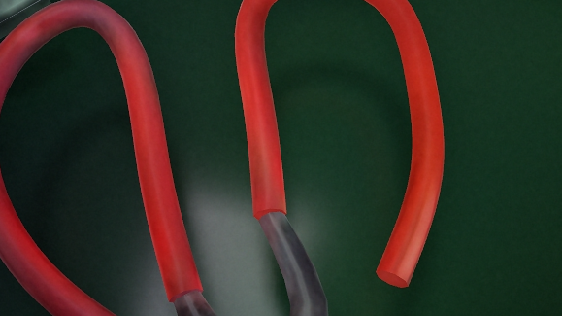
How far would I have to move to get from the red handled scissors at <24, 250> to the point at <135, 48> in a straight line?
approx. 4.2 centimetres
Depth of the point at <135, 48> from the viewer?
approx. 13.5 centimetres
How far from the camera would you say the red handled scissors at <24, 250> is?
approx. 11.7 centimetres
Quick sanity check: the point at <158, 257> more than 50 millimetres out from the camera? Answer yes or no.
yes
